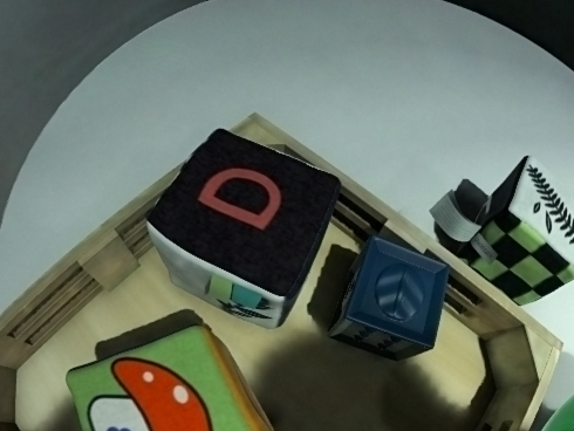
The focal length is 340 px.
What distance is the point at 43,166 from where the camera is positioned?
0.275m

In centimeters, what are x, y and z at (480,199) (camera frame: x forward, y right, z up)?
(29.1, 18.5, 1.4)

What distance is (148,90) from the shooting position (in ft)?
1.102

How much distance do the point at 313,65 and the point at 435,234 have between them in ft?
0.794

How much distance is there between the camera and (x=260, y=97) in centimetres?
33.8

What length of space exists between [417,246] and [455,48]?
0.413 m

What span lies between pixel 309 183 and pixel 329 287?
0.283 feet

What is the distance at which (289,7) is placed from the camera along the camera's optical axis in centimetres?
45.9

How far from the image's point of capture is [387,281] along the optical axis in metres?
0.184

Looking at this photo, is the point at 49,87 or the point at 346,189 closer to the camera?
the point at 346,189

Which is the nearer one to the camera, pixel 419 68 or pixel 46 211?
pixel 46 211

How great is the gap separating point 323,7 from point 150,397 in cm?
54.4

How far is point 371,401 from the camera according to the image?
194 millimetres

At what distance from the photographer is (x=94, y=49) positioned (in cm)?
51.3

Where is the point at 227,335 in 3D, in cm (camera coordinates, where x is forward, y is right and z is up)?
(21.1, -3.9, -7.8)

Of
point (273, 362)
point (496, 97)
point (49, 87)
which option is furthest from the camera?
point (49, 87)

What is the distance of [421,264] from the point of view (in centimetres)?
19.1
